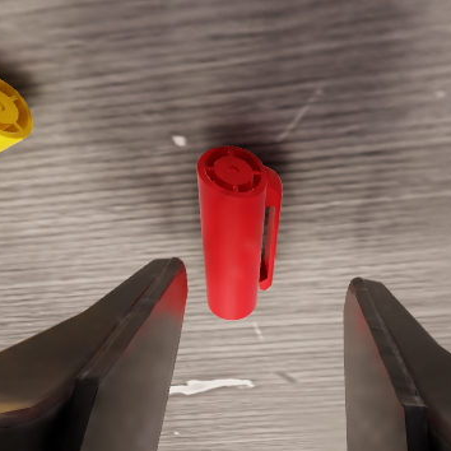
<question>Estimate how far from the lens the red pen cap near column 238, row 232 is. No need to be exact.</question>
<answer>6 inches</answer>
